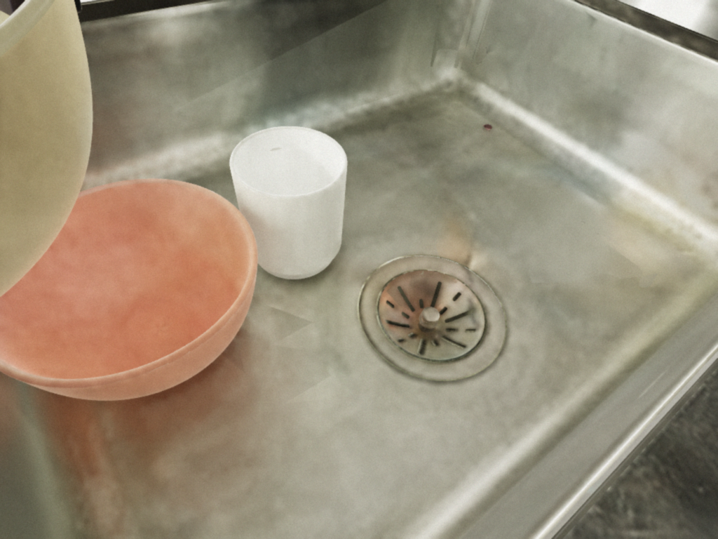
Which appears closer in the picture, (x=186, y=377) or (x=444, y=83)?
(x=186, y=377)

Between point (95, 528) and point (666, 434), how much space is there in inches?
10.16

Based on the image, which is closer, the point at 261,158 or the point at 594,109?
the point at 261,158

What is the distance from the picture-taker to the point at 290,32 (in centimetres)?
39.5

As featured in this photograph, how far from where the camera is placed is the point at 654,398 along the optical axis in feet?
0.533

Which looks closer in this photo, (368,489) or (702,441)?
(702,441)

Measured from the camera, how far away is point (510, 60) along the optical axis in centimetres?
47.7

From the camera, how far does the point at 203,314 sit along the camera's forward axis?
0.307m

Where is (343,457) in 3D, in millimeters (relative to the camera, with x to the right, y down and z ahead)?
(-9, 113, 258)

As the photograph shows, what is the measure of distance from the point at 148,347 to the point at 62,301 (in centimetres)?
6.2

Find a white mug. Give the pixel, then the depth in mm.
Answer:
[280, 202], 268 mm

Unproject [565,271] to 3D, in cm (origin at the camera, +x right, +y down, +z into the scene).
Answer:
(17.6, 0.2, 36.6)

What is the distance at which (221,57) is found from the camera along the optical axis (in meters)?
0.372

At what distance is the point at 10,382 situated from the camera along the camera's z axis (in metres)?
0.232

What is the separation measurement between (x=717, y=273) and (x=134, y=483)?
1.518 feet

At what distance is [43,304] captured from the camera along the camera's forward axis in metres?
0.269

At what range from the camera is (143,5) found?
317mm

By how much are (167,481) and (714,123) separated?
47.9 cm

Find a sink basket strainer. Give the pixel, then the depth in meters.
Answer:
[454, 317], 0.351 meters
